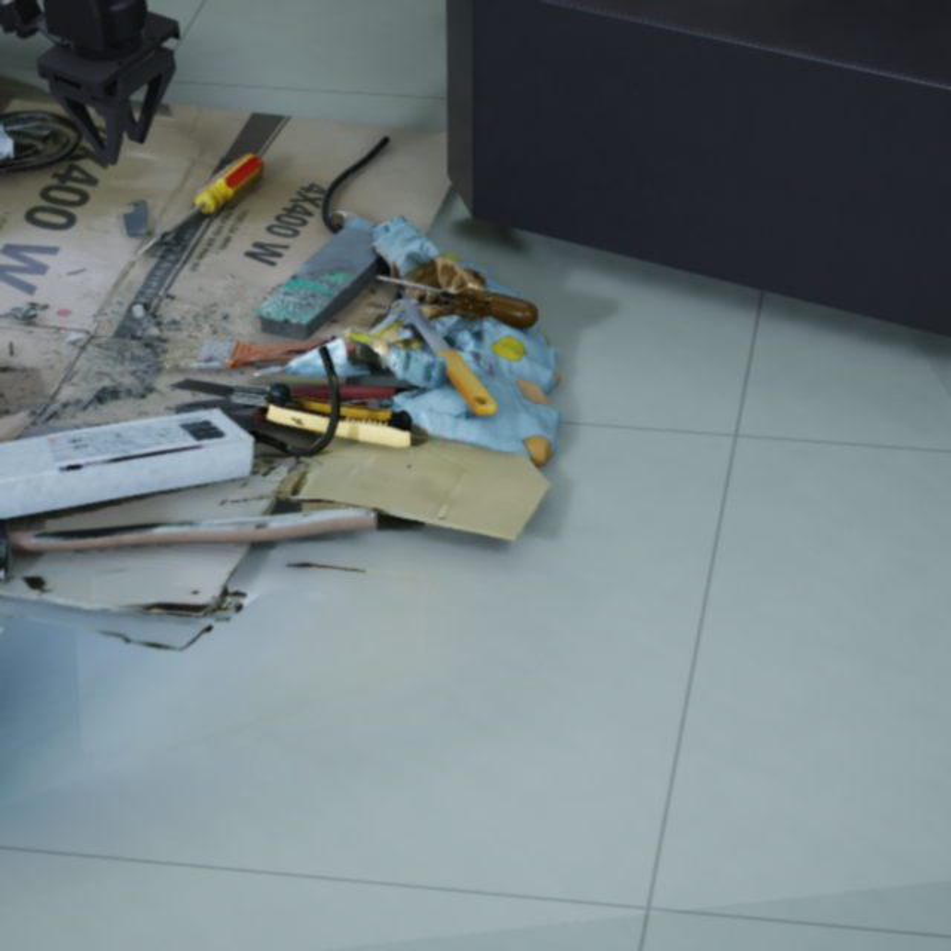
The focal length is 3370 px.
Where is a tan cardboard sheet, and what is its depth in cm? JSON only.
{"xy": [434, 488], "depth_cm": 245.9}
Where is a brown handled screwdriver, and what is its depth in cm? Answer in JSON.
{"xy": [473, 300], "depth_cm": 267.0}
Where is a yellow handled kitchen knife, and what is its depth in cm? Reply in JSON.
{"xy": [443, 349], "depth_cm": 260.8}
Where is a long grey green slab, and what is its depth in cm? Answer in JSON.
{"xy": [352, 262], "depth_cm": 277.0}
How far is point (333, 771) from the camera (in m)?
2.189
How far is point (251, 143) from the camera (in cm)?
302.5
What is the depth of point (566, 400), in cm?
262.5
